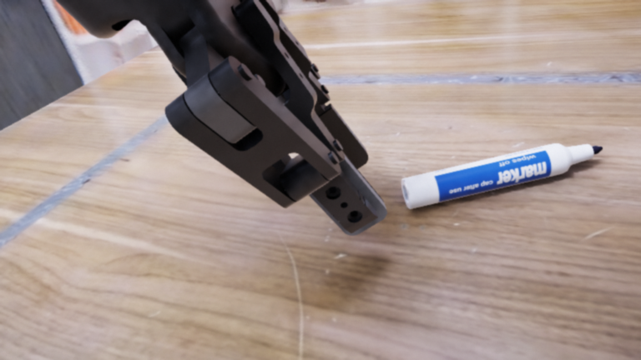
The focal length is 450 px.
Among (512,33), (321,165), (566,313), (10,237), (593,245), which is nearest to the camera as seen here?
(321,165)

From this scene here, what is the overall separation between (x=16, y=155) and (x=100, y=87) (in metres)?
0.160

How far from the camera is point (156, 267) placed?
0.261 meters

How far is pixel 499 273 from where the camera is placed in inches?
8.27

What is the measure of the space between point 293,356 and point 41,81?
192.0 centimetres

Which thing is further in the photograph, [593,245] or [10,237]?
[10,237]

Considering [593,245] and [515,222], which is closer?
[593,245]

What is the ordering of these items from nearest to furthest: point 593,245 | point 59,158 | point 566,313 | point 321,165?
1. point 321,165
2. point 566,313
3. point 593,245
4. point 59,158

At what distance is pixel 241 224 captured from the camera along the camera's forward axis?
27.9cm

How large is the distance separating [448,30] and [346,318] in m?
0.394

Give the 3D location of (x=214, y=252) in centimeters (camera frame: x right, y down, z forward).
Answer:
(-6.2, 4.2, 26.3)

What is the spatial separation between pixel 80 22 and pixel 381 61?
1.143 ft

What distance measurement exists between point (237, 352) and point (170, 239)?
105 mm

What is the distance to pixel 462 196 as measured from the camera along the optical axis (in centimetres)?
25.4

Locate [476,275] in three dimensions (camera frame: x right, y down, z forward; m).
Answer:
(0.074, 0.045, 0.212)

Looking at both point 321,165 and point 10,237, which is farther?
point 10,237

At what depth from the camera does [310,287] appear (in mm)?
226

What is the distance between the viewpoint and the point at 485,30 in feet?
1.559

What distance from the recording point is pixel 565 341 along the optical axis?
0.581 ft

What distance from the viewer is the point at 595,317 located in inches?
7.19

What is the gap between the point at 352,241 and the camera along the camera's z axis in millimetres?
248

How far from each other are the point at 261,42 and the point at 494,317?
0.148 metres

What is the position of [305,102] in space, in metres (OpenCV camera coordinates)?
(-0.005, -0.028, 0.165)
